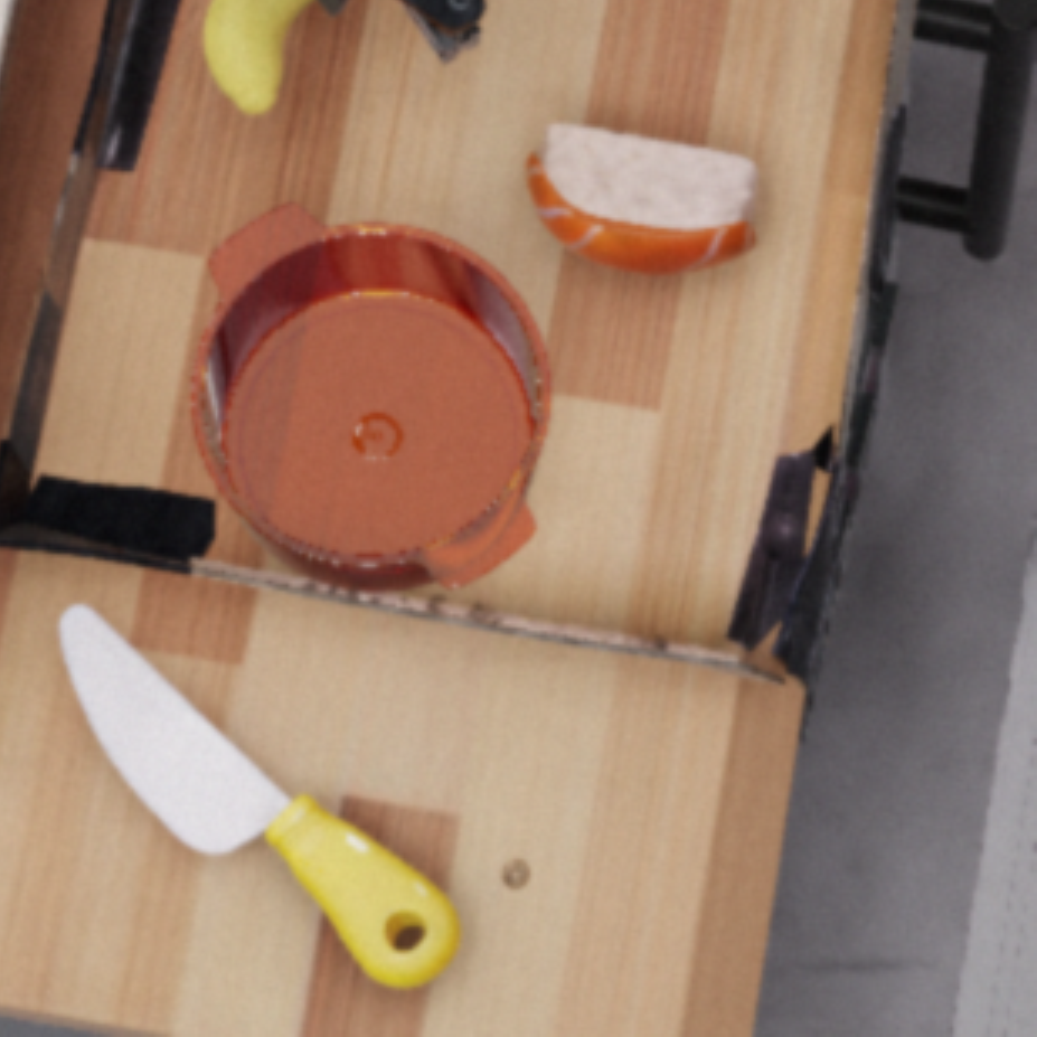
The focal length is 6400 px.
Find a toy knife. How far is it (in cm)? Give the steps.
Location: (192, 786)
Opposite edges: (67, 669), (442, 971)
Size in pixels = √((442 - 67)² + (971 - 669)²) = 481 px
Actual size ≈ 12.0 cm
Depth = focal length · actual size / size in pixels = 6400 · 12.0 / 481 = 159.7 cm
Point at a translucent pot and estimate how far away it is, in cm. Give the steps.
Location: (437, 390)
Opposite edges: (344, 590), (396, 224)
Size in pixels = √((396 - 344)² + (590 - 224)²) = 370 px
Actual size ≈ 8.9 cm
Depth = focal length · actual size / size in pixels = 6400 · 8.9 / 370 = 153.9 cm
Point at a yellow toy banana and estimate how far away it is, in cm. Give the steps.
Location: (250, 55)
Opposite edges: (208, 10), (285, 40)
Size in pixels = √((285 - 208)² + (40 - 10)²) = 83 px
Actual size ≈ 2.0 cm
Depth = focal length · actual size / size in pixels = 6400 · 2.0 / 83 = 154.2 cm
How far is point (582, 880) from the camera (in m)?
1.527
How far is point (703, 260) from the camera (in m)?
1.557
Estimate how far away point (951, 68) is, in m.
2.145
